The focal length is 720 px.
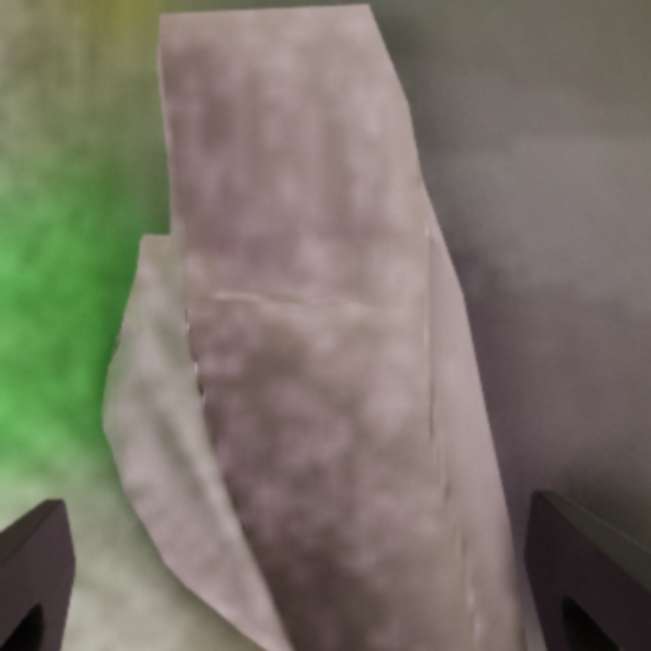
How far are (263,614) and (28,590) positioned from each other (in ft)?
0.277

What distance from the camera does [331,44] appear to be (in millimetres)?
78

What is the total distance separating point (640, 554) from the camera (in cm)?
9.0

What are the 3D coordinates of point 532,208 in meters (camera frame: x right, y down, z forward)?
(0.029, -0.017, 0.105)

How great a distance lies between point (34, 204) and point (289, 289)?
14.3 cm

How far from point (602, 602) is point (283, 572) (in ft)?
0.140

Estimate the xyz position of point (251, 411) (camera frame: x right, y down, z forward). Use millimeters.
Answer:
(-7, 8, 67)

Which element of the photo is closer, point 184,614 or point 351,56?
point 351,56

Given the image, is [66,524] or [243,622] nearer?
[66,524]

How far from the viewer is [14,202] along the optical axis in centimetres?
19.0

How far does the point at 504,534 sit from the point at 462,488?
1.03 inches

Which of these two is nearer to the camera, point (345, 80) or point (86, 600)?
point (345, 80)

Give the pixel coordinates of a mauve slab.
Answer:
(265, 490)

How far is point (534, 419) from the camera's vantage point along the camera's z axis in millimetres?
118

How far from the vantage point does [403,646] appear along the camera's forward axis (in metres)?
0.073

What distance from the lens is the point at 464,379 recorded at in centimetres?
8.7

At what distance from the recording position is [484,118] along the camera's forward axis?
10.4 centimetres

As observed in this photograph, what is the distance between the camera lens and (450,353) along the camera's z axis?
0.081 metres
